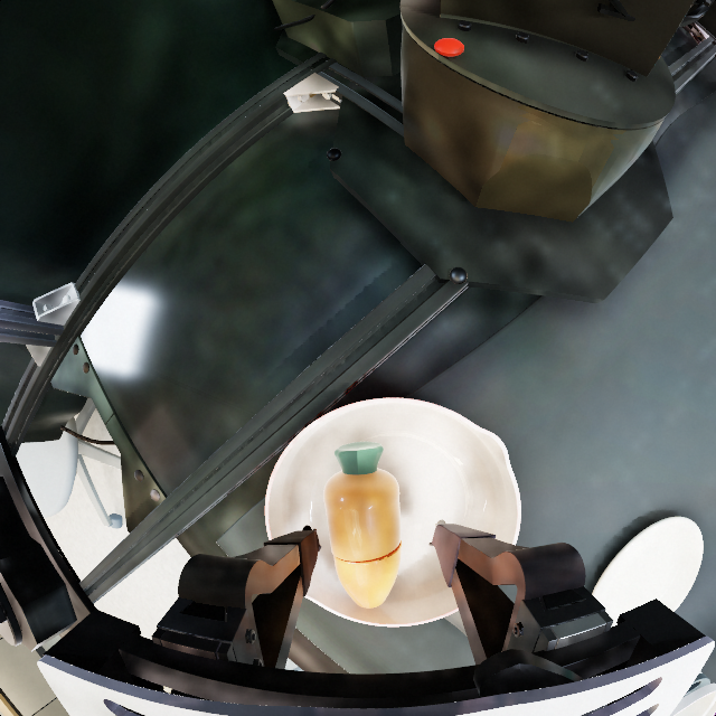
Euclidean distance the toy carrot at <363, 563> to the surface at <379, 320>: 109 millimeters
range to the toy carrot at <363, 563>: 133 millimeters
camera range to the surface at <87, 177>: 148 millimeters
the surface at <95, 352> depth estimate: 206 millimeters
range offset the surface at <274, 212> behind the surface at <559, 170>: 82 millimeters
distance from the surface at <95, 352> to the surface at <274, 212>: 166 millimeters
